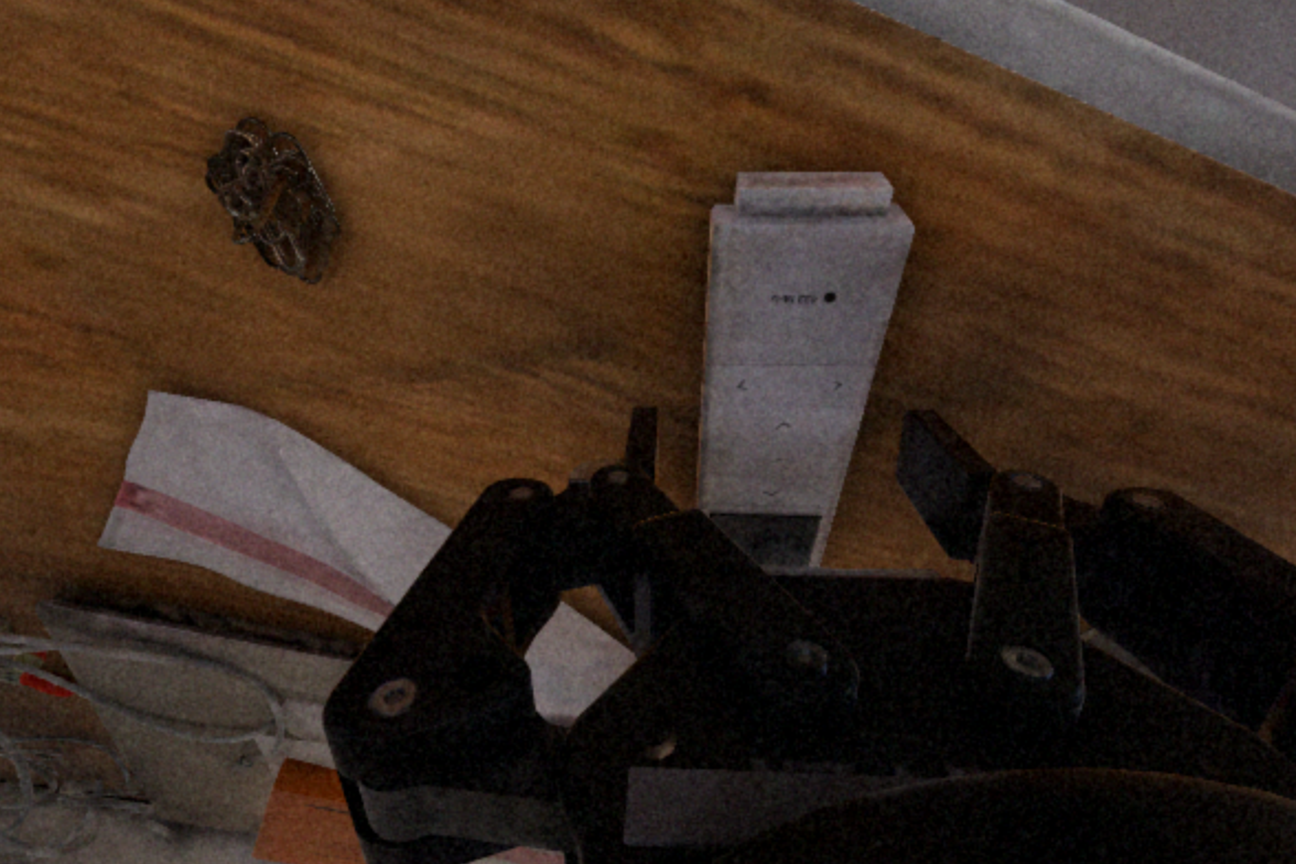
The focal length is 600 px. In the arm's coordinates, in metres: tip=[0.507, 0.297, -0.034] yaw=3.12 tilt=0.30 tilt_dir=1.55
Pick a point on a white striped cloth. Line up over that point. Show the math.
White striped cloth: pixel (212, 514)
Where the gripper would land: (772, 415)
Gap right in the picture ≈ -0.188 m
Gap up in the picture ≈ -0.044 m
Picture right, in the arm's axes = (cos(yaw), sin(yaw)) = (cos(3.12), sin(3.12)) = (-1.000, 0.022)
Picture up, in the arm's axes = (-sin(yaw), cos(yaw)) = (-0.022, -1.000)
Move = gap right × picture right + gap up × picture up = -0.188 × (-1.000, 0.022) + (-0.044) × (-0.022, -1.000) = (0.189, 0.040) m
Target = tip + move = (0.507, 0.297) + (0.189, 0.040) = (0.696, 0.337) m
Distance to move = √(0.189² + 0.040²) = 0.193 m
Lined up already (within 0.02 m)? 0.193 ≥ 0.02, so no
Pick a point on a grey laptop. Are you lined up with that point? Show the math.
Grey laptop: pixel (117, 618)
Where the gripper would land: (772, 415)
Gap right in the picture ≈ -0.262 m
Gap up in the picture ≈ -0.112 m
Picture right, in the arm's axes = (cos(yaw), sin(yaw)) = (cos(3.12), sin(3.12)) = (-1.000, 0.022)
Picture up, in the arm's axes = (-sin(yaw), cos(yaw)) = (-0.022, -1.000)
Move = gap right × picture right + gap up × picture up = -0.262 × (-1.000, 0.022) + (-0.112) × (-0.022, -1.000) = (0.264, 0.106) m
Target = tip + move = (0.507, 0.297) + (0.264, 0.106) = (0.771, 0.403) m
Distance to move = √(0.264² + 0.106²) = 0.284 m
Lined up (within 0.02 m)? 0.284 ≥ 0.02, so no
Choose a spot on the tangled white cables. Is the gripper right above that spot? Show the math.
Tangled white cables: pixel (16, 754)
Where the gripper would land: (772, 415)
Gap right in the picture ≈ -0.378 m
Gap up in the picture ≈ -0.227 m
Picture right, in the arm's axes = (cos(yaw), sin(yaw)) = (cos(3.12), sin(3.12)) = (-1.000, 0.022)
Picture up, in the arm's axes = (-sin(yaw), cos(yaw)) = (-0.022, -1.000)
Move = gap right × picture right + gap up × picture up = -0.378 × (-1.000, 0.022) + (-0.227) × (-0.022, -1.000) = (0.383, 0.219) m
Target = tip + move = (0.507, 0.297) + (0.383, 0.219) = (0.890, 0.516) m
Distance to move = √(0.383² + 0.219²) = 0.441 m
Lined up (within 0.02 m)? 0.441 ≥ 0.02, so no
